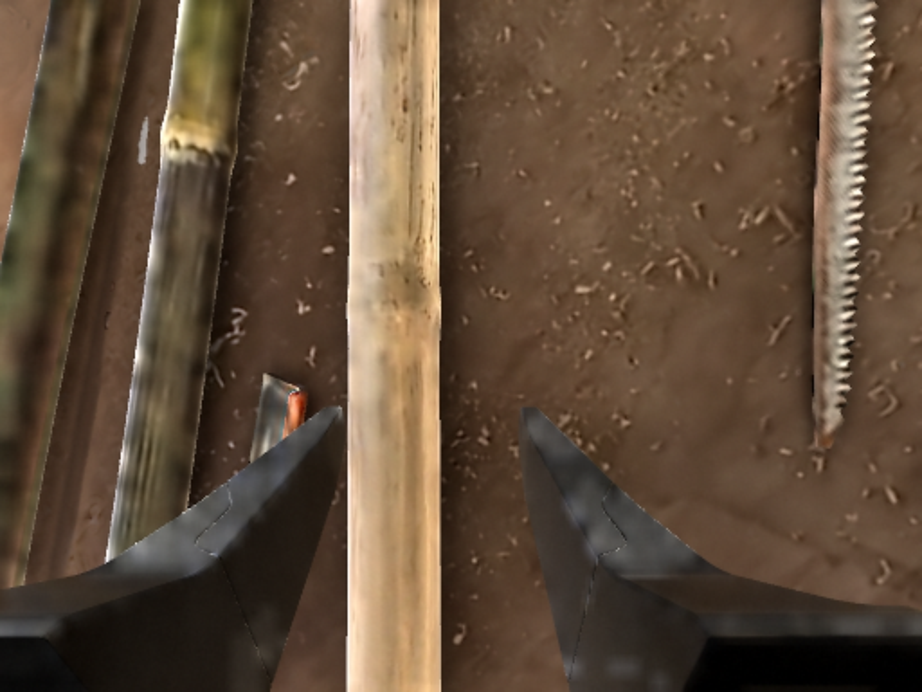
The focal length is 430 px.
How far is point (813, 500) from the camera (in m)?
0.153
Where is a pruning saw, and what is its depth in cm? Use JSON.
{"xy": [847, 67], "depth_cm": 15.0}
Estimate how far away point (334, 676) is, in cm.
18.4
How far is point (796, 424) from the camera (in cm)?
15.5
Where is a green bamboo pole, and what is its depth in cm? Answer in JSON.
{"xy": [188, 309], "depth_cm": 18.1}
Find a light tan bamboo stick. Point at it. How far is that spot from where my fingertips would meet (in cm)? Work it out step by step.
Where the fingertips would meet: pixel (432, 423), depth: about 11.6 cm
Light tan bamboo stick: pixel (407, 128), depth: about 15.1 cm
Ahead = object depth - fingertip depth = 15.1 - 11.6 = 3.5 cm
Right of the fingertips: about -1.1 cm
Down from the fingertips: about -9.6 cm
Distance = sqrt(ahead^2 + right^2 + down^2) = sqrt(3.5^2 + (-1.1)^2 + (-9.6)^2) = 10.3 cm
